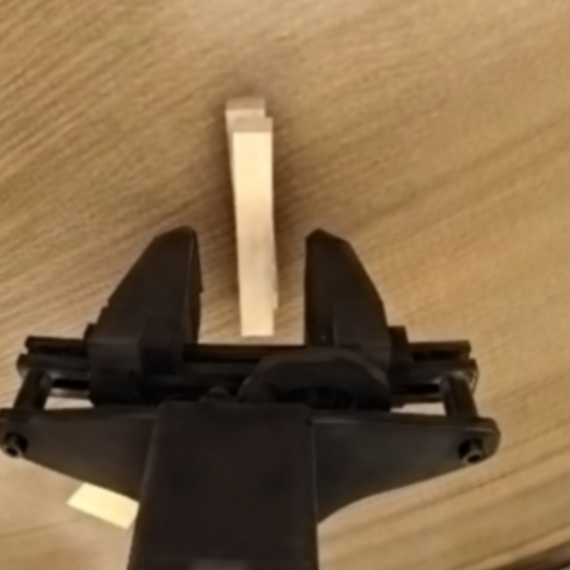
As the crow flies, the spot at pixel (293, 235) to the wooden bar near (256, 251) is 2.5 cm.
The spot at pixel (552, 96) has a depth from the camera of 17.4 cm.
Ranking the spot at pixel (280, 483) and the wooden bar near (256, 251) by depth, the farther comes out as the wooden bar near (256, 251).
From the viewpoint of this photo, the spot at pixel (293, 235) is 20.3 cm away.
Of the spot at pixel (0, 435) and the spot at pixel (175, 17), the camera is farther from the spot at pixel (175, 17).
